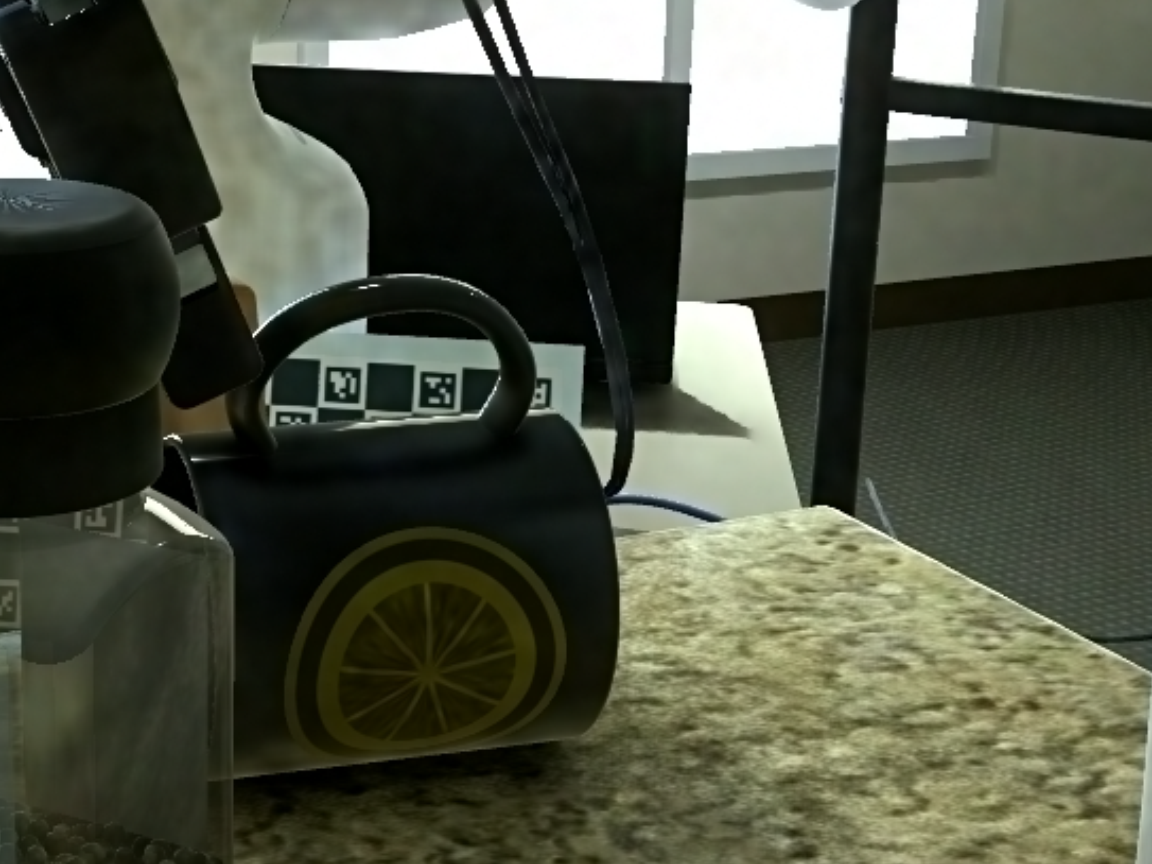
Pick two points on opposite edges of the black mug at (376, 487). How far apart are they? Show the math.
Real size ≈ 11.5 cm
Endpoints: (320, 288), (452, 753)
Size in the image = √((452 - 320)² + (753 - 288)²) = 483 px
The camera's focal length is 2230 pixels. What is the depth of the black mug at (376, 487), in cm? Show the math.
Distance from the camera = focal length × real size / size in the image = 2230 × 11.5 / 483 = 53.1 cm
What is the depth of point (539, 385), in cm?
93.0
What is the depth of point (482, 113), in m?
1.619
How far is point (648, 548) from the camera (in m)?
0.705
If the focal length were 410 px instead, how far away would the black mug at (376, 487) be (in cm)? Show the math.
Distance from the camera = focal length × real size / size in the image = 410 × 11.5 / 483 = 9.8 cm
